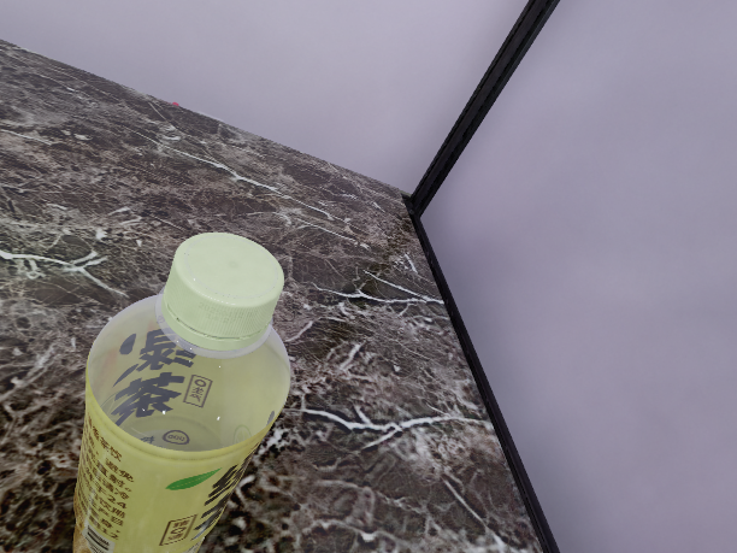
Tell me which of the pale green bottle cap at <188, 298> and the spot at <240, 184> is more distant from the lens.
The spot at <240, 184>.
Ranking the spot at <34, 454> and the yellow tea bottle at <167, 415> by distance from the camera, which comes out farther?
The spot at <34, 454>.
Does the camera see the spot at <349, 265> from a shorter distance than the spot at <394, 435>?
No.
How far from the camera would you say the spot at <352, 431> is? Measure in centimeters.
~34.4 cm.
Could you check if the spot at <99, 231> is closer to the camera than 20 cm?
No.
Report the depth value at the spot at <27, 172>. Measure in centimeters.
~39.3 cm.
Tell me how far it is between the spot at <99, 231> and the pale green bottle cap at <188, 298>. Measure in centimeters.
~34.5 cm.
